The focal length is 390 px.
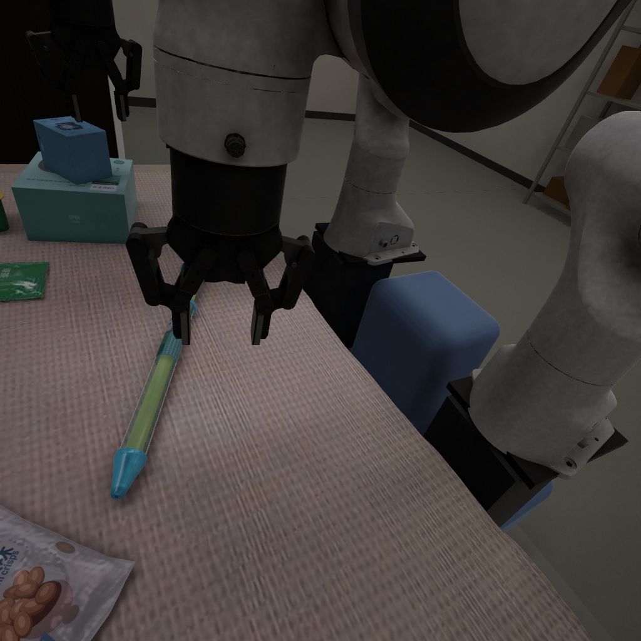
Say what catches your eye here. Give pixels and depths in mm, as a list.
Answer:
- small blue box [70,138]: 621 mm
- green toy tube [140,429]: 421 mm
- large teal box [74,221]: 679 mm
- green flat packet [25,282]: 592 mm

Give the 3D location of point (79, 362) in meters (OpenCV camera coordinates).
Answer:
(-0.310, 0.054, 0.506)

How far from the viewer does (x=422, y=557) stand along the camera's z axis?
0.402 metres

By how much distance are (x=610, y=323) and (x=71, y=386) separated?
602 mm

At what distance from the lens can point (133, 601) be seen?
33.1 cm

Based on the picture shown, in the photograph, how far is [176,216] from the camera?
26.9cm

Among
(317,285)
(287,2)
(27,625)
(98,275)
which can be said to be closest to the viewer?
(287,2)

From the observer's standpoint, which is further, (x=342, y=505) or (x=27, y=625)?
(x=342, y=505)

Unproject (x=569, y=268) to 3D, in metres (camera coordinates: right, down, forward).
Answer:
(0.267, -0.056, 0.422)

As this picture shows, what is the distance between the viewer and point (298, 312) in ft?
2.191

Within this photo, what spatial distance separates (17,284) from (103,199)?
191 mm

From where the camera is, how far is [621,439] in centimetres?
56.7

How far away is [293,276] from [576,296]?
0.305m

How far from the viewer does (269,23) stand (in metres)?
0.189

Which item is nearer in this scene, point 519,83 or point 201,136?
point 519,83

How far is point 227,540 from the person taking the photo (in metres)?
0.380

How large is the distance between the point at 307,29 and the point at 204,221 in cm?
12.0

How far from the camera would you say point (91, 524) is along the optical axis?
369mm
